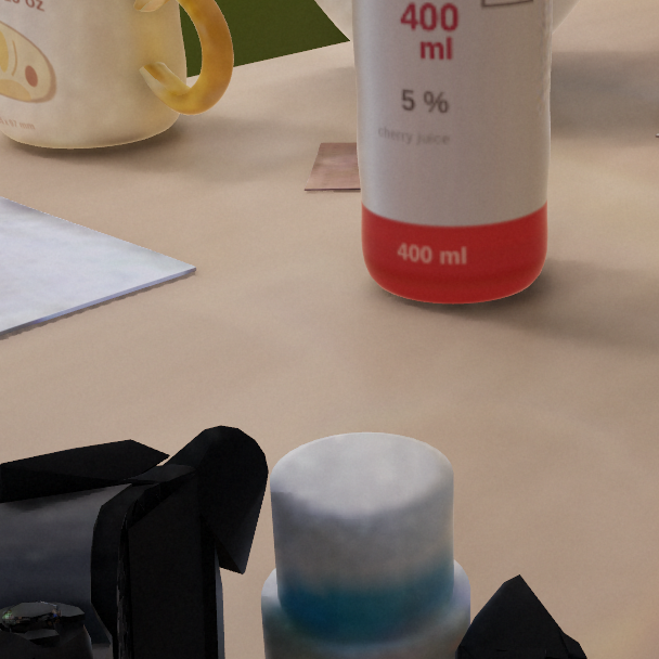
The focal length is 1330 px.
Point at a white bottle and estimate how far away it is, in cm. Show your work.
Pixel: (480, 240)
Opposite edges: (356, 132), (550, 132)
Size in pixels = 550 - 356 = 194 px
Real size ≈ 6.1 cm
Depth = focal length × real size / size in pixels = 1330 × 6.1 / 194 = 41.8 cm
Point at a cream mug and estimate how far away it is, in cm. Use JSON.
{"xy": [69, 37], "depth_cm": 56.5}
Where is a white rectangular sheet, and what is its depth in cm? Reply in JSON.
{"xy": [10, 273], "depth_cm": 45.1}
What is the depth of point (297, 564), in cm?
15.4
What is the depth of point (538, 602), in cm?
16.3
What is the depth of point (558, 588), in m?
0.29
